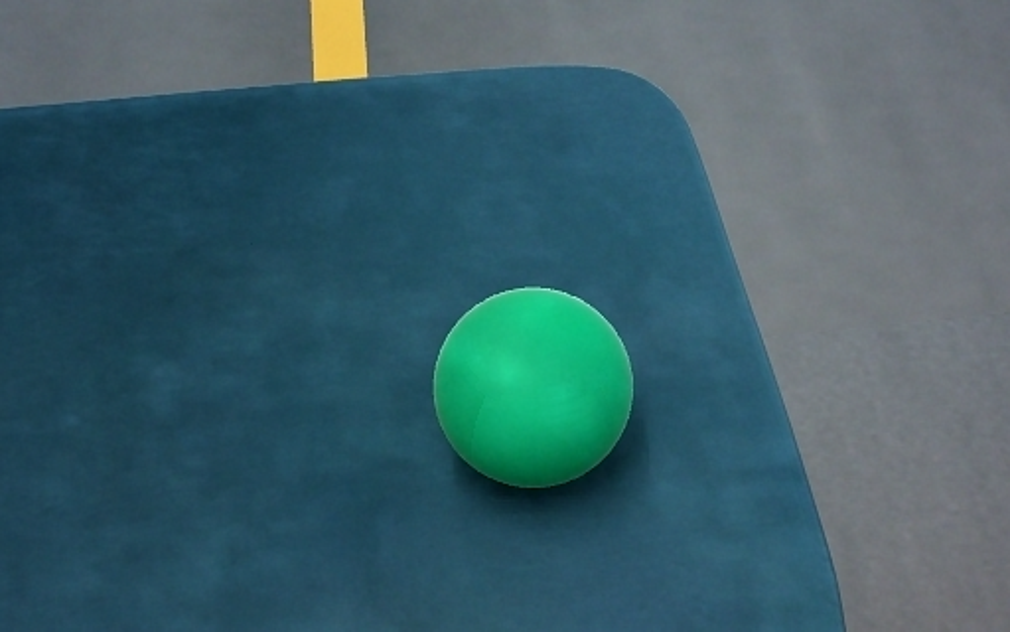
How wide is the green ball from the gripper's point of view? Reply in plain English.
Looks like 63mm.
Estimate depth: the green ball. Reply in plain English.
I'd estimate 747mm.
